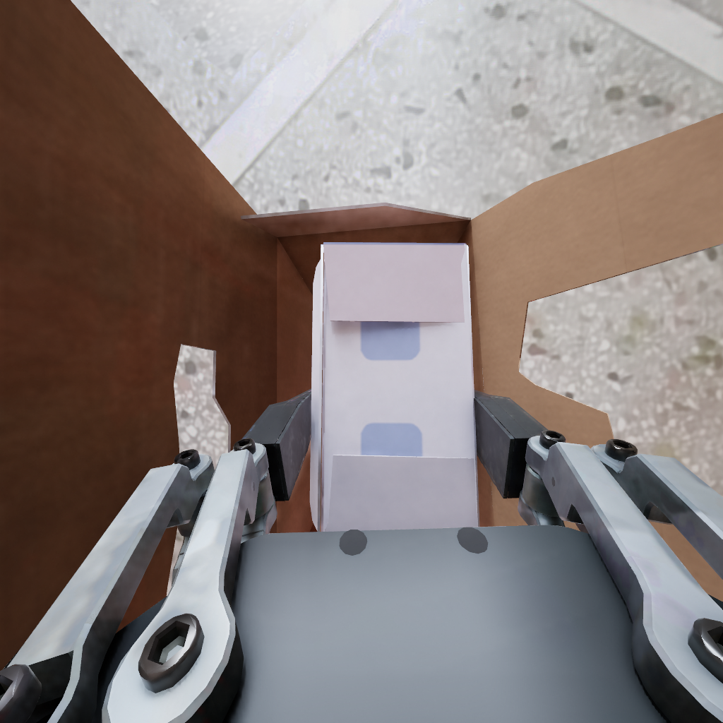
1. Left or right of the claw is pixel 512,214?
right
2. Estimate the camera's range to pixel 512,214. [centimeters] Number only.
18.3
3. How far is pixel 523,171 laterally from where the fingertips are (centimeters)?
right by 20.8
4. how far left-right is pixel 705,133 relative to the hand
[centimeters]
right by 13.8
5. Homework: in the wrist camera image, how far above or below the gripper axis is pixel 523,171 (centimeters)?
up by 20.2
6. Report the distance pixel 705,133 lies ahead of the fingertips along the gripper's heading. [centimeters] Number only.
1.6
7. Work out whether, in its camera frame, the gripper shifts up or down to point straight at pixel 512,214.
up
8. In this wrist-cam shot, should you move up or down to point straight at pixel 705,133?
up
